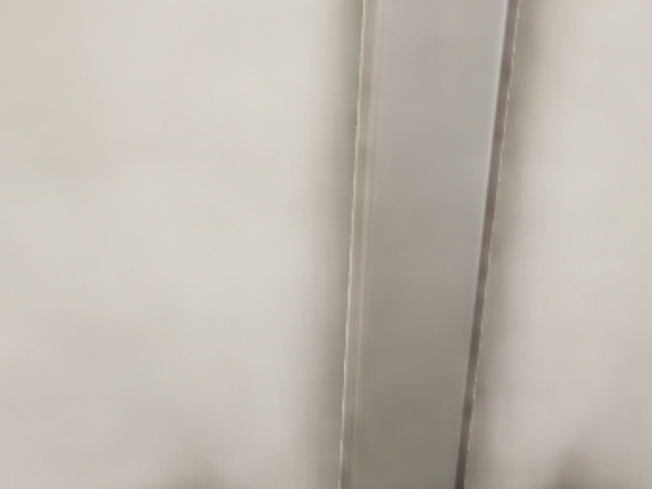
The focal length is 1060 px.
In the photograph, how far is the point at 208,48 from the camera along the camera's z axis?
3.23 inches

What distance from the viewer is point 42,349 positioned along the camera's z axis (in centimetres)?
9.5

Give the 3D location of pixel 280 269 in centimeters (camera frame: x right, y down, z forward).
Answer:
(-0.4, 0.2, 9.2)

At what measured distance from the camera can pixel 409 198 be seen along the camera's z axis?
3.22 inches

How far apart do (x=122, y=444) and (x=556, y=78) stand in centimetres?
5.2

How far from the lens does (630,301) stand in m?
0.094

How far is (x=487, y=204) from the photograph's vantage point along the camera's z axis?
0.082 m

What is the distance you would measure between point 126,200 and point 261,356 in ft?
0.063

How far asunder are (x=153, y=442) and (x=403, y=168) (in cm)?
3.8

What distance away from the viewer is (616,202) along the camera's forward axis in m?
0.089

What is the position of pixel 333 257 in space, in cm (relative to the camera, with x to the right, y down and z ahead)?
(0.1, 0.1, 9.1)

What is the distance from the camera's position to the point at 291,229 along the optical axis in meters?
0.090

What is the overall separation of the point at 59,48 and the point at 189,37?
0.010 meters

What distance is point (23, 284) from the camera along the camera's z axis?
0.301 ft

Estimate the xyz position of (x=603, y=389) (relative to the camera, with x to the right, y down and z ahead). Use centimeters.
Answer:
(2.5, 1.3, 9.8)

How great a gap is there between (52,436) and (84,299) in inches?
0.62

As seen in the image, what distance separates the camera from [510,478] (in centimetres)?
10.3
